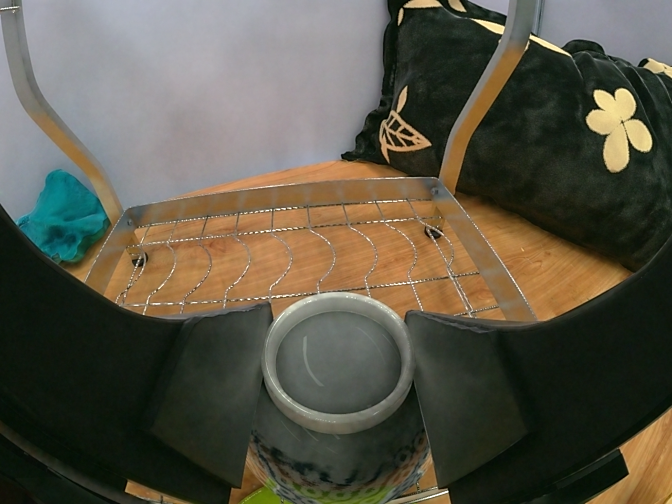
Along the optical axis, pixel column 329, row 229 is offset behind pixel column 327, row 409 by 27.1 cm.
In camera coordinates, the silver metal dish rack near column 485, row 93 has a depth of 19.8 cm.
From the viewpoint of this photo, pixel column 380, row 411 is 8.1 cm away.
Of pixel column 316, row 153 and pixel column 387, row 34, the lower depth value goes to pixel column 387, row 34.
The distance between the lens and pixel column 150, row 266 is 31.1 cm.
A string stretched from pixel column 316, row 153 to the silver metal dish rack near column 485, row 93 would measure 35.5 cm.
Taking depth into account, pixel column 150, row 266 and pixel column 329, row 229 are 23.4 cm apart.
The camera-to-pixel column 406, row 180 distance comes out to 30.4 cm.
